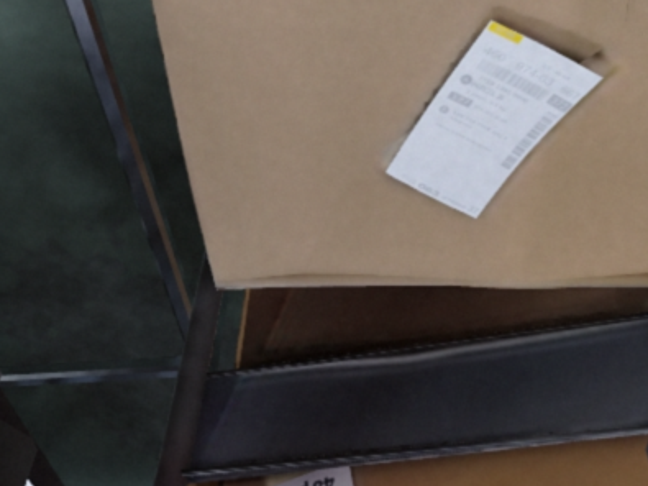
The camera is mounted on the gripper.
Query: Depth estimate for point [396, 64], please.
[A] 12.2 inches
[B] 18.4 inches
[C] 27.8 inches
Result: [B]
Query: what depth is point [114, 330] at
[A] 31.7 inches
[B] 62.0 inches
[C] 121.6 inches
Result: [B]
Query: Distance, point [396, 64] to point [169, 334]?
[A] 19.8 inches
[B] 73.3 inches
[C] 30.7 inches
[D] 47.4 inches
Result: [D]
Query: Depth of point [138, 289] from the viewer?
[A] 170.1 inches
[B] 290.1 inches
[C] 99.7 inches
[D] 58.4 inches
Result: [D]
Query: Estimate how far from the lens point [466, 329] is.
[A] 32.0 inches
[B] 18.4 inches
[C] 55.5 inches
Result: [A]
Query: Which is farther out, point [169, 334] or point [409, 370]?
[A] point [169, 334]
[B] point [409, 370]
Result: [A]
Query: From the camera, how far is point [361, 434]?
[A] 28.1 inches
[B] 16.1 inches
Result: [A]
